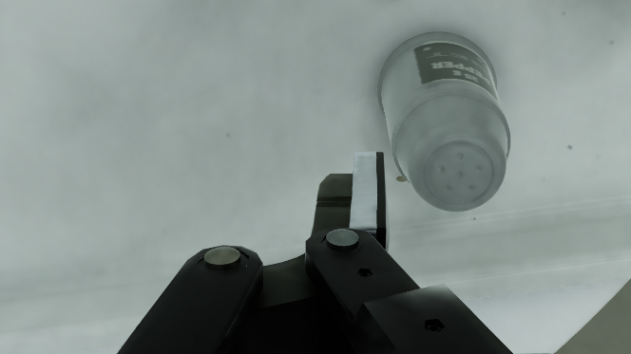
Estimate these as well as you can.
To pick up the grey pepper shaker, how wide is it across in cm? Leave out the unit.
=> 3.6
